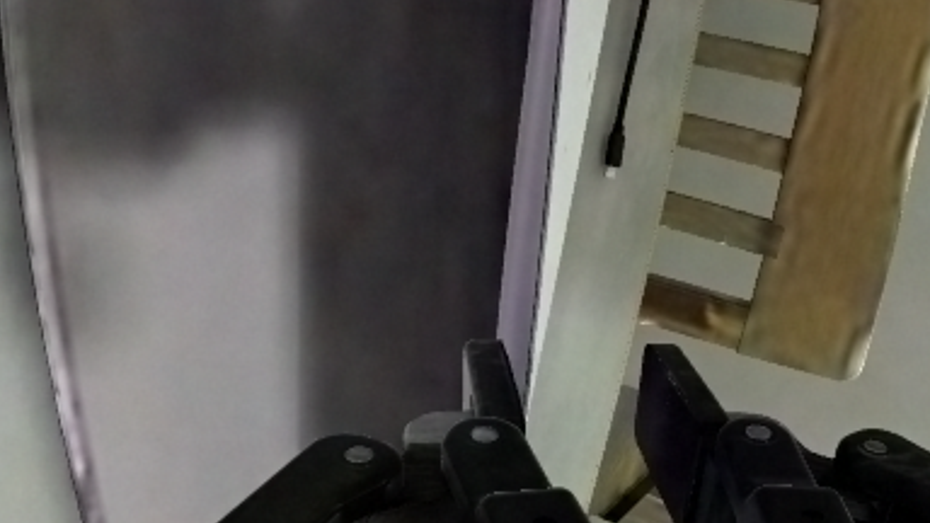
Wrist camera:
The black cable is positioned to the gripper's right.
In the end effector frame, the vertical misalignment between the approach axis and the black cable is 0.009 meters up.
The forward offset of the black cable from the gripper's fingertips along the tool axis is 0.259 meters.
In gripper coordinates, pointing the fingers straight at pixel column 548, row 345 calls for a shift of 0.038 meters right and 0.097 meters down.
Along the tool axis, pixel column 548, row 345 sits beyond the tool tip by 0.246 meters.
